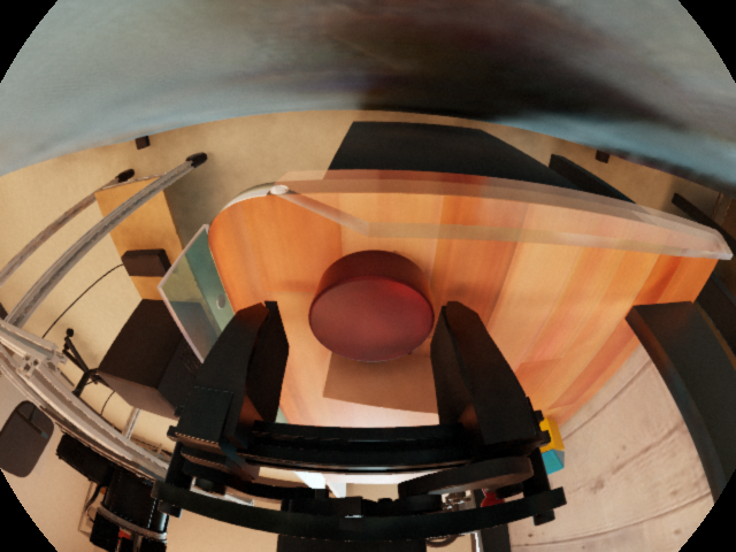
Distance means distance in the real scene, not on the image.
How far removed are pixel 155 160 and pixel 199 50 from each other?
67.8cm

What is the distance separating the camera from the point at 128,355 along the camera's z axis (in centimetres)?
47.0

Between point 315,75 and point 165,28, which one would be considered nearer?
point 165,28

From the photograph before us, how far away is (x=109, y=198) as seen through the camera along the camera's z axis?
44.0 cm

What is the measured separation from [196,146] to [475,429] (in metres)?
0.743

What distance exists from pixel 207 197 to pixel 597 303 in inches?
30.39

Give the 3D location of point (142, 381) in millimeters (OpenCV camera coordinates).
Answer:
(-461, 215, 428)

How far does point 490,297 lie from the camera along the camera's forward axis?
0.339 ft

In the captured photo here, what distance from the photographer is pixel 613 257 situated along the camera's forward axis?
89 millimetres

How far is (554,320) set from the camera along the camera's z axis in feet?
0.368

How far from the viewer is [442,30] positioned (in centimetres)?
9.3

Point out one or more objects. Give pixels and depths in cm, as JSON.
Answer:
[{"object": "dark red cylinder", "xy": [352, 319], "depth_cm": 8.7}]

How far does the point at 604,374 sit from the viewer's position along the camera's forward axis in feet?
0.496

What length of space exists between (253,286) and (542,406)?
0.692 feet

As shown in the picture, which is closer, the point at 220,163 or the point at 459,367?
the point at 459,367

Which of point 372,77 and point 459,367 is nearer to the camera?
point 459,367

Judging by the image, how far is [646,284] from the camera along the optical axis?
98 mm

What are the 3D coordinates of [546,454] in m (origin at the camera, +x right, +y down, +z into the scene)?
(0.143, 0.143, 0.165)
